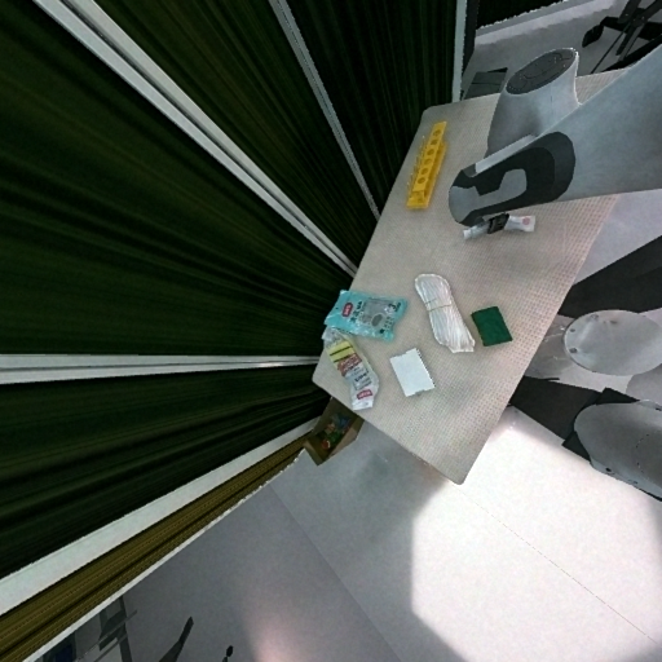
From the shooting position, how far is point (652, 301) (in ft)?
2.008

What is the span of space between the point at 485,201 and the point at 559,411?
24.80 inches

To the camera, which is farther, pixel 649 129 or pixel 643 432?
pixel 643 432

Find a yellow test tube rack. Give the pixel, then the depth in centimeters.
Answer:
[428,167], 64.1 centimeters

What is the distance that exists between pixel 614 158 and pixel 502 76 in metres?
2.060

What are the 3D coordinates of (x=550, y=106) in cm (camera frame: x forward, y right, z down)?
(26.7, 30.3, -31.0)

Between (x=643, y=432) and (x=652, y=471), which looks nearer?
(x=652, y=471)

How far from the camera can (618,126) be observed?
14.6cm

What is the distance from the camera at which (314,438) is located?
54.20 inches

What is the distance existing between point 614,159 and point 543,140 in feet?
0.199

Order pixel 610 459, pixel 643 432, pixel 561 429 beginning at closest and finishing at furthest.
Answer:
pixel 643 432, pixel 610 459, pixel 561 429

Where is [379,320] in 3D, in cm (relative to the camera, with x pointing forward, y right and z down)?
(71.5, 18.0, -4.1)

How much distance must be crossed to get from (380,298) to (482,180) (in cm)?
47.7

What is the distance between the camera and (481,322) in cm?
56.2

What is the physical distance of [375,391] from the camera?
0.704 m

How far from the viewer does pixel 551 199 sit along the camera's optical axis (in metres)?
0.201

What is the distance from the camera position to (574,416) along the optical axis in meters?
0.473

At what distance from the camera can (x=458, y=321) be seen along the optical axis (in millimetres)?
595
